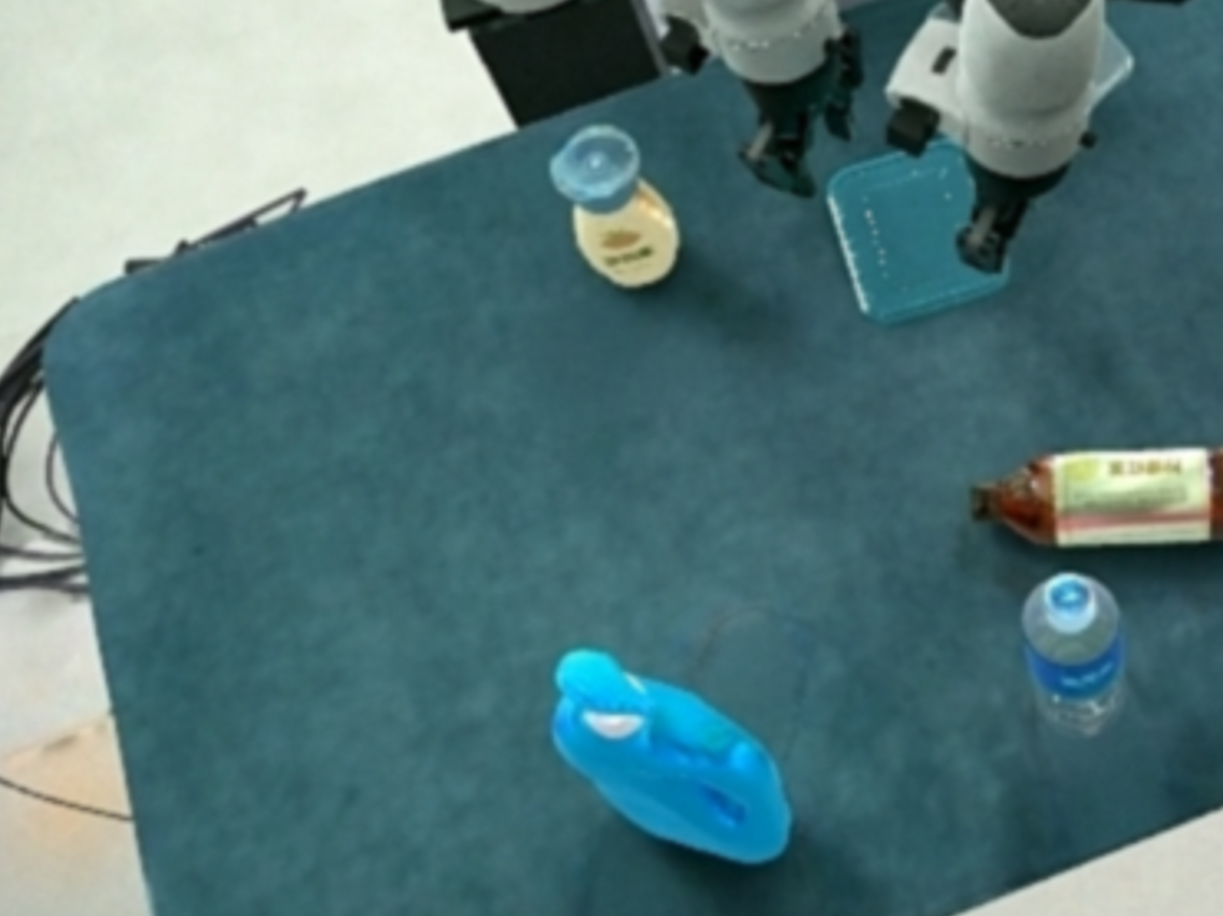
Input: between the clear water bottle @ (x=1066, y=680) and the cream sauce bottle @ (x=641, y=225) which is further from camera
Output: the cream sauce bottle
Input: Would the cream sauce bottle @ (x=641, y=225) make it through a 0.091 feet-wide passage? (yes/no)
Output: no
